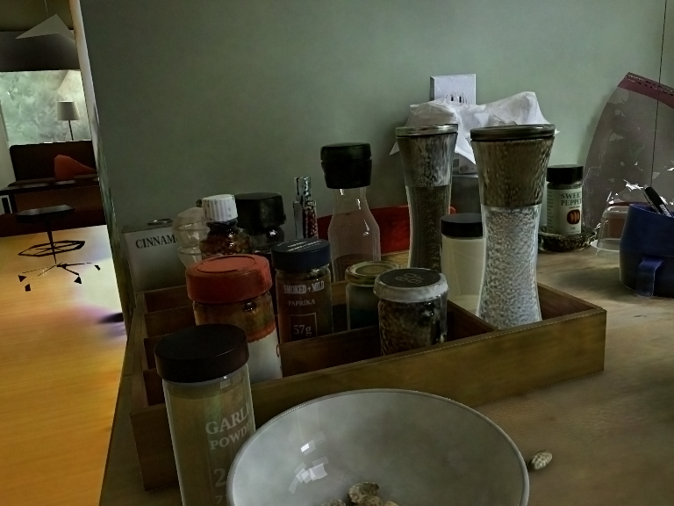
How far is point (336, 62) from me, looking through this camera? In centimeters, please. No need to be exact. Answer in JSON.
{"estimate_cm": 68}
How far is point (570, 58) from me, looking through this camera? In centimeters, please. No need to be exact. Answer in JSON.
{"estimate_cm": 79}
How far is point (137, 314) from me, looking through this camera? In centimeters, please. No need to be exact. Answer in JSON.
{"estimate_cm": 49}
